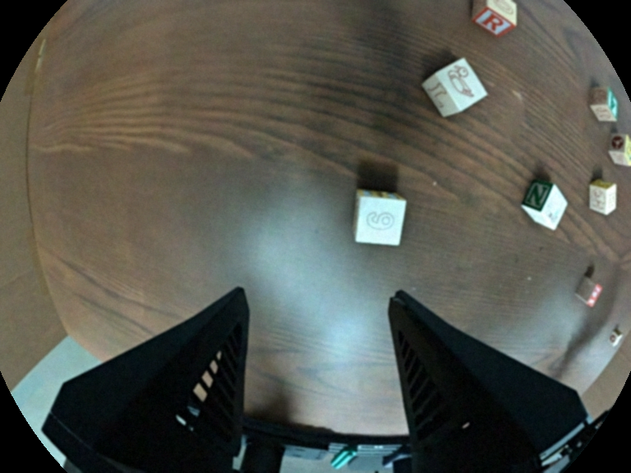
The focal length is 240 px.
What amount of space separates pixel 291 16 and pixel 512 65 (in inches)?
7.60

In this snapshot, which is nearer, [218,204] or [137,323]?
[218,204]

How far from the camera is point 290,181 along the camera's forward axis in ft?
0.56

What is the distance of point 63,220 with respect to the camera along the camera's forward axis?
212mm

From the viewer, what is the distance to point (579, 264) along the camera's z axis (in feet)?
0.54

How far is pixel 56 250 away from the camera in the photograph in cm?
23.7

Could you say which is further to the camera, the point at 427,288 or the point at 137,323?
the point at 137,323

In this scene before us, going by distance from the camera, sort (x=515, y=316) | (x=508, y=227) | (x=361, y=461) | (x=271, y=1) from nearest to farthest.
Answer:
(x=271, y=1)
(x=508, y=227)
(x=515, y=316)
(x=361, y=461)

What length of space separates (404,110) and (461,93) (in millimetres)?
45

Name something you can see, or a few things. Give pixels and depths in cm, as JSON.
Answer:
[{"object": "white block", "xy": [384, 219], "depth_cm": 14.5}]

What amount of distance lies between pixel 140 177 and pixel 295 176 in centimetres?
15.5

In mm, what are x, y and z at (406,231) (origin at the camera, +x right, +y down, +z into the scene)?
(71, -4, 176)

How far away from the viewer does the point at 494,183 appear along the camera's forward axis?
0.15 metres

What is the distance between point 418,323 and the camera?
6.3 centimetres

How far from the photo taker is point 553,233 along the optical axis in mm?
159

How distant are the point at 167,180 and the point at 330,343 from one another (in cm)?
22.0

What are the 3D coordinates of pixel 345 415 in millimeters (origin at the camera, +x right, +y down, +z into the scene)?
(43, 255, 269)

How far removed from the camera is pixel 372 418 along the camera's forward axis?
0.27 meters
